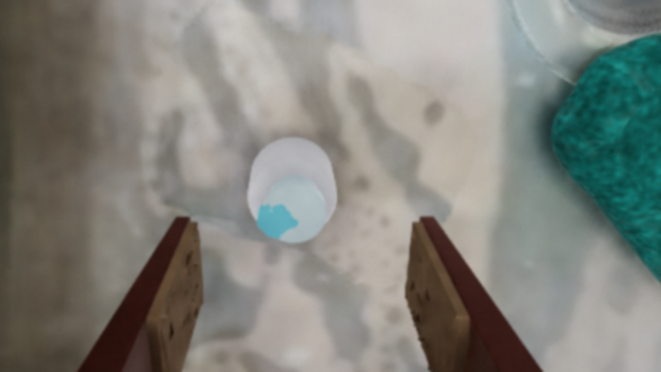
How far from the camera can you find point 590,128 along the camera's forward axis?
0.172 meters

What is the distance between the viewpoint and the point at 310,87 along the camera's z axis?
0.178 meters

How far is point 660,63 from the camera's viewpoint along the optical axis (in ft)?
0.542

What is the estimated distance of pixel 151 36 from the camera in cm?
16.2

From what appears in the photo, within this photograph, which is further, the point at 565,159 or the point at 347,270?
the point at 347,270

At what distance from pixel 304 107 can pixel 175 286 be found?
0.322 ft

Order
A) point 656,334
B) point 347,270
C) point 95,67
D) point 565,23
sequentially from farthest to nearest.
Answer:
1. point 656,334
2. point 347,270
3. point 565,23
4. point 95,67

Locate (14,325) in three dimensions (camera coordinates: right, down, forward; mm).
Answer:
(-120, 53, 183)

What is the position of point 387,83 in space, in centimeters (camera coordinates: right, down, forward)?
(2.0, -3.7, 18.2)

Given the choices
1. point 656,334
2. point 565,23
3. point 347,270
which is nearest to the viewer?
point 565,23

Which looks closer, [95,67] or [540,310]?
[95,67]

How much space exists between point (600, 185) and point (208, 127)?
5.46 inches

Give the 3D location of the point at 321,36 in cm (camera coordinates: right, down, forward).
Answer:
(-0.3, -5.1, 17.2)

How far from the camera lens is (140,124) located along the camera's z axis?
173 mm

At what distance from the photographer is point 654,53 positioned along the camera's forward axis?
0.167 metres

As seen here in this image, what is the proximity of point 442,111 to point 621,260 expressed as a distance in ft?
0.337

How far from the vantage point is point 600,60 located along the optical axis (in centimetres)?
17.5

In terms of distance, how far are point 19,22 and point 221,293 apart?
121mm

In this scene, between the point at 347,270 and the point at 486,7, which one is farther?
the point at 347,270

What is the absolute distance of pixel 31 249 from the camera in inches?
6.93

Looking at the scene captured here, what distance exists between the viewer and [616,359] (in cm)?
23.5

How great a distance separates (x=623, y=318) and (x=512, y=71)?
12.3 centimetres

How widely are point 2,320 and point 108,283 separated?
38 millimetres
